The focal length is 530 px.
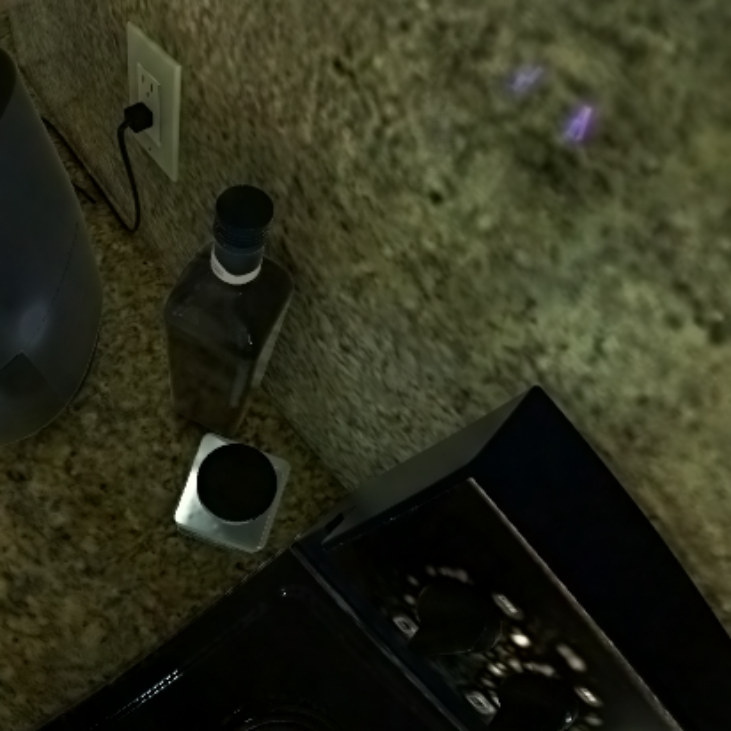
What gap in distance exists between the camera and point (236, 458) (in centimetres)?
34.8

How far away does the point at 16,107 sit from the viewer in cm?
25.0

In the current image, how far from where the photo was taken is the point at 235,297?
12.29 inches

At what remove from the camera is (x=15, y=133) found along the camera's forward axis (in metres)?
0.253

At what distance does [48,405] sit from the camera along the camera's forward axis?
1.326 ft

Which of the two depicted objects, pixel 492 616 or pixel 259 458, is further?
pixel 259 458

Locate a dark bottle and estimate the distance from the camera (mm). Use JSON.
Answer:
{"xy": [231, 362], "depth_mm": 346}

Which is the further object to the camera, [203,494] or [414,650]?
[203,494]

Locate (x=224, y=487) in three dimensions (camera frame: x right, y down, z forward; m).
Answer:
(-0.092, 0.082, 0.338)

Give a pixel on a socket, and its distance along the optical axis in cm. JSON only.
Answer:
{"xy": [153, 84], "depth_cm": 32.7}

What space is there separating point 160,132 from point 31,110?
0.370 ft

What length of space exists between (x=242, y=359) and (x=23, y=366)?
0.561ft

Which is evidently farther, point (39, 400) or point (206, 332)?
point (39, 400)

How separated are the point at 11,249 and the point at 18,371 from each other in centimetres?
10.3

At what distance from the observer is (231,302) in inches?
12.31

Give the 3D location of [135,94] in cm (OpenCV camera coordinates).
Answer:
(-18.3, -21.8, 36.0)

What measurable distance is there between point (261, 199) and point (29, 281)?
17.8 centimetres

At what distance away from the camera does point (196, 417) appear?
0.495m

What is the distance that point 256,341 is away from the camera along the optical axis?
1.077 ft
